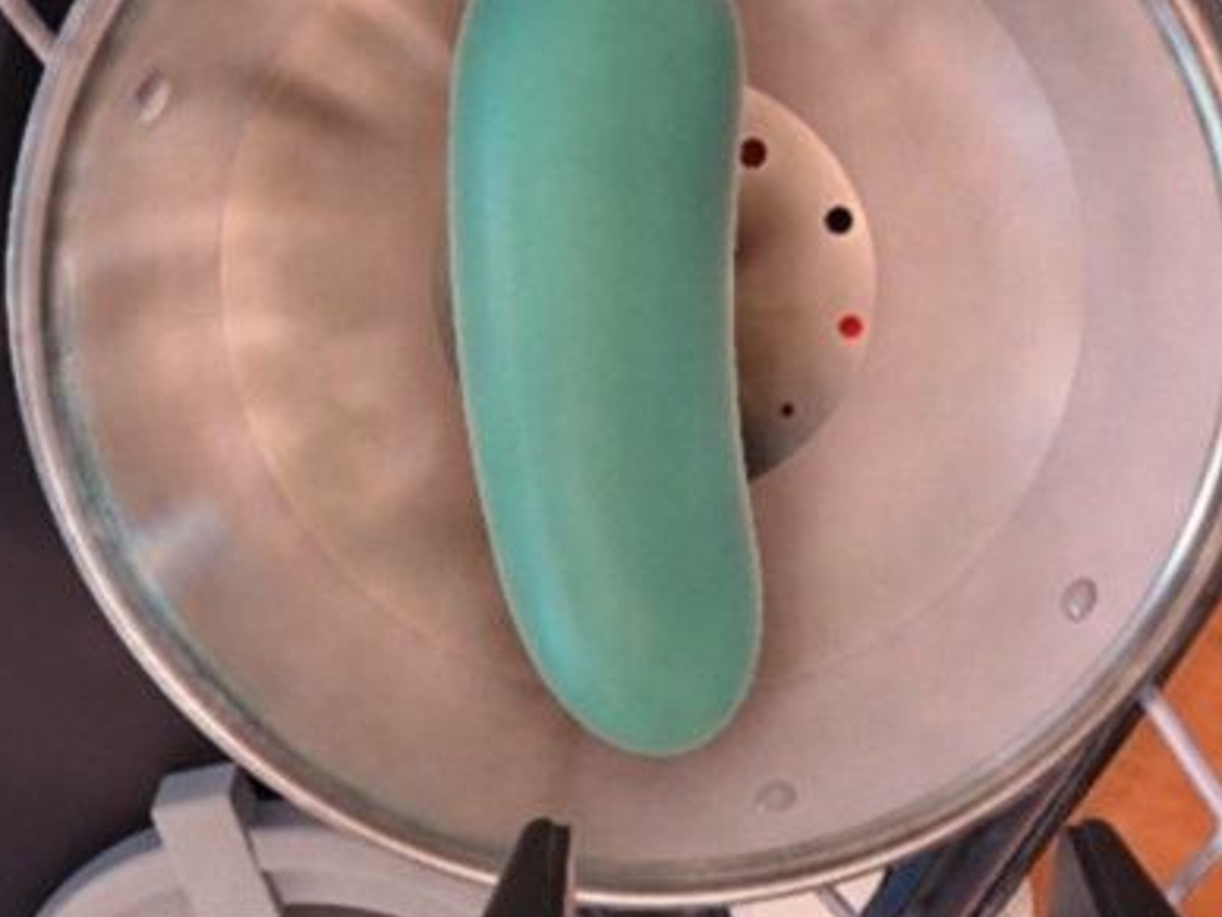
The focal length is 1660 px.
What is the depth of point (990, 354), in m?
0.152
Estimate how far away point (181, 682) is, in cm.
14.0
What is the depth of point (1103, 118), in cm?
13.2
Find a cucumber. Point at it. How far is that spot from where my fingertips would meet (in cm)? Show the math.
Where the fingertips would meet: pixel (812, 897), depth ≈ 10.4 cm
Cucumber: pixel (606, 196), depth ≈ 12.2 cm
Ahead = object depth − fingertip depth = 12.2 − 10.4 = 1.8 cm
Right of the fingertips ≈ -1.4 cm
Down from the fingertips ≈ -4.9 cm
Distance = √(ahead² + right² + down²) = √(1.8² + (-1.4)² + (-4.9)²) = 5.4 cm
